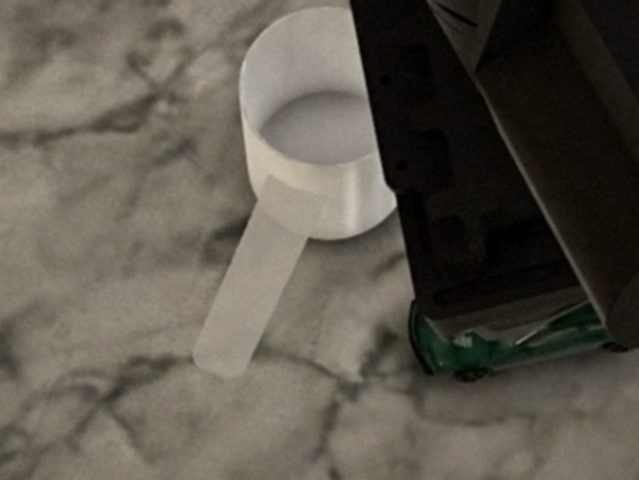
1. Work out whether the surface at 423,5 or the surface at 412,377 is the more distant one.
surface at 412,377
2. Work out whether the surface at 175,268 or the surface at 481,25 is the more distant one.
surface at 175,268
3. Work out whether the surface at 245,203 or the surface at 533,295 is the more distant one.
surface at 245,203
